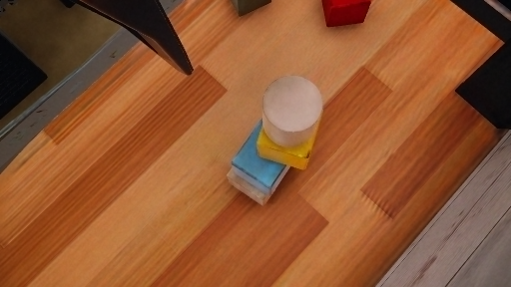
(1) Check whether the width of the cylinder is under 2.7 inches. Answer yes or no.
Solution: Yes
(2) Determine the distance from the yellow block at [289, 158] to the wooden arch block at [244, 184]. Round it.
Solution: Straight line: 2 inches.
